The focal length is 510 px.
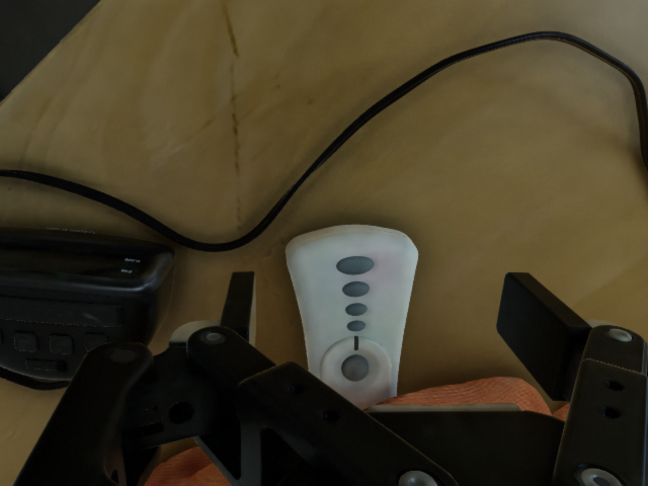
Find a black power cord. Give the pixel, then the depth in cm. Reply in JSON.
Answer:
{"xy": [262, 227], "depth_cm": 24.5}

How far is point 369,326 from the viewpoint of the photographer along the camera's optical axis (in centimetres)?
24.2

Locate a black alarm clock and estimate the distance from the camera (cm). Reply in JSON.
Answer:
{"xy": [103, 292], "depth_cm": 21.4}

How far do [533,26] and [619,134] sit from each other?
0.228ft

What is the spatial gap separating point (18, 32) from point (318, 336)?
61.6cm

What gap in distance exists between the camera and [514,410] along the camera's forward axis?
9.9 cm

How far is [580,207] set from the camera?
267 millimetres

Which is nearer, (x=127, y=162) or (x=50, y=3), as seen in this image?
(x=127, y=162)

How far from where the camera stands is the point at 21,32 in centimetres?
62.0

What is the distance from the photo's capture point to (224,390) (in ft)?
0.326

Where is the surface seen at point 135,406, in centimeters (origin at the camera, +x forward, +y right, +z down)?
(10.3, -3.9, 3.4)

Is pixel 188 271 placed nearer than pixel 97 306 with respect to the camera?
No

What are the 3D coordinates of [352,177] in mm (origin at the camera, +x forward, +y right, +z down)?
(251, 14, -32)

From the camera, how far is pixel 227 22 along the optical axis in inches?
8.73

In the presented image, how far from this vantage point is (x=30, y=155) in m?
0.233

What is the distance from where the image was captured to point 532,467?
8.5 cm

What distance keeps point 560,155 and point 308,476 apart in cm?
22.7

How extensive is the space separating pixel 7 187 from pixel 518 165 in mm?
248

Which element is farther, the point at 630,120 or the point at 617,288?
the point at 617,288
